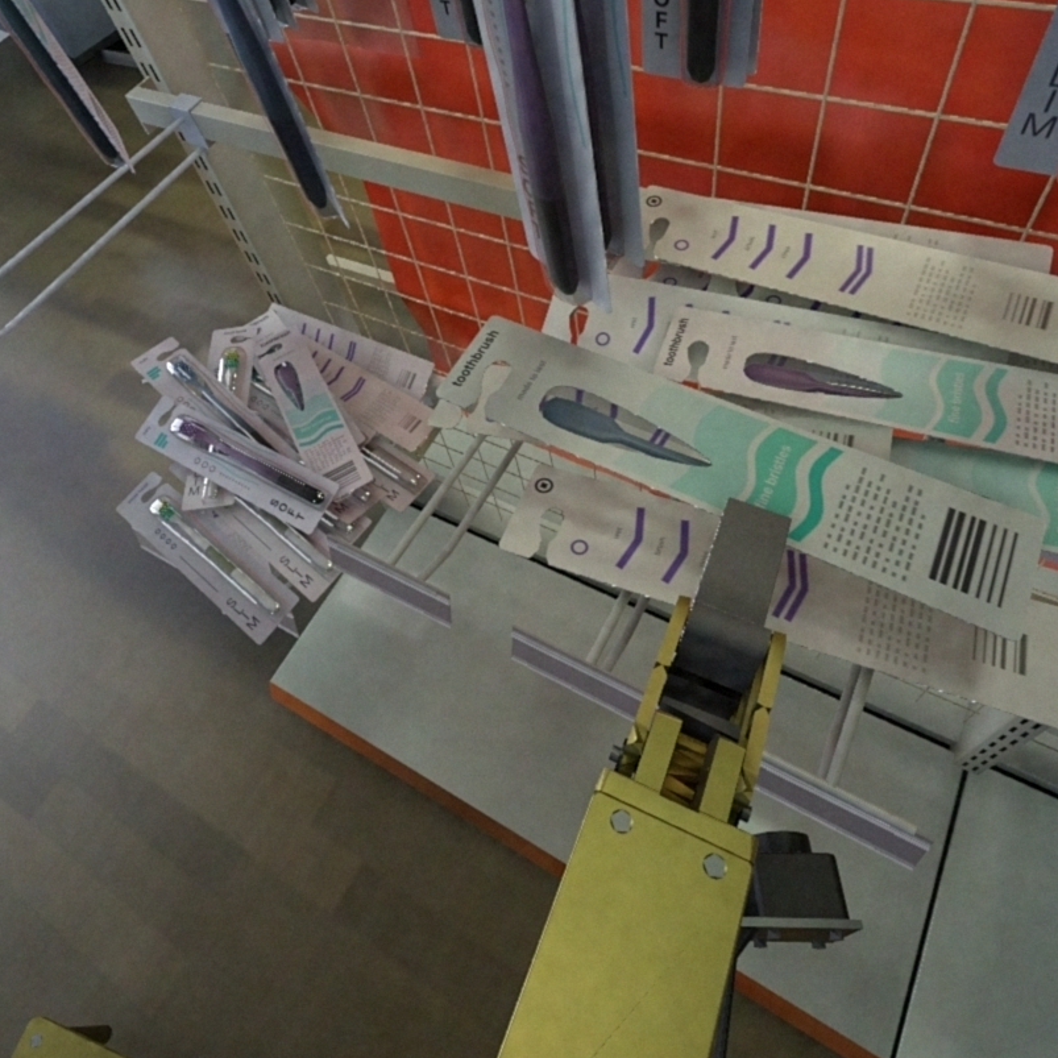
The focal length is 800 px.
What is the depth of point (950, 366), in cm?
39.1
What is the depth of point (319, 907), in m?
1.16
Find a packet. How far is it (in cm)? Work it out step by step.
Location: (256, 613)
Edge pixels: (187, 577), (227, 535)
Apparent size = sqrt((227 - 187)**2 + (577 - 535)**2) = 58 px
Physical size ~ 5.2 cm
Depth = focal length * physical size / apparent size = 800 * 5.2 / 58 = 71.7 cm
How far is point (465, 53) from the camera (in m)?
0.63
